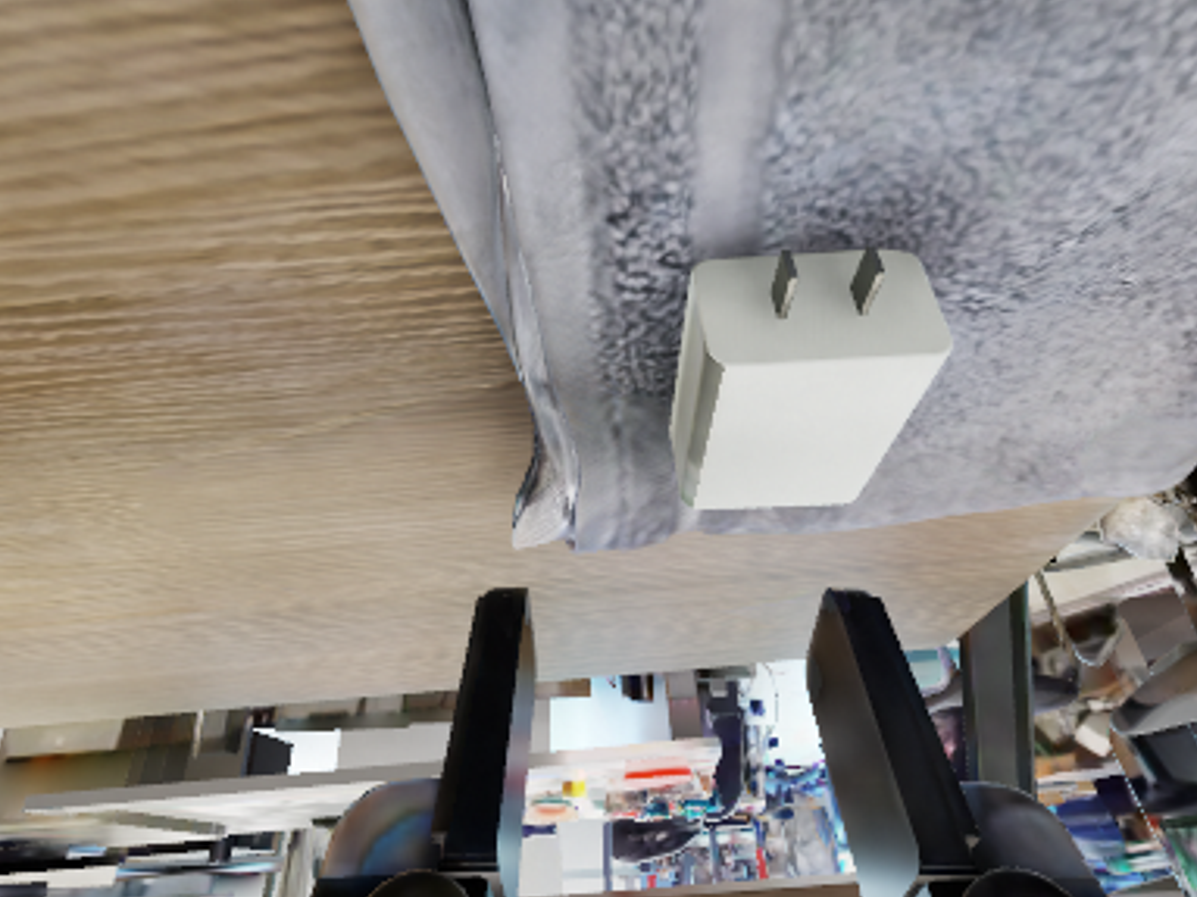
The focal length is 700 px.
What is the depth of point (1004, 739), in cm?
39.8
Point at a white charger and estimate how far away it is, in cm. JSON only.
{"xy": [795, 351], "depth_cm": 10.4}
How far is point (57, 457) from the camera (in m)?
0.19
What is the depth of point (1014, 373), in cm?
15.0
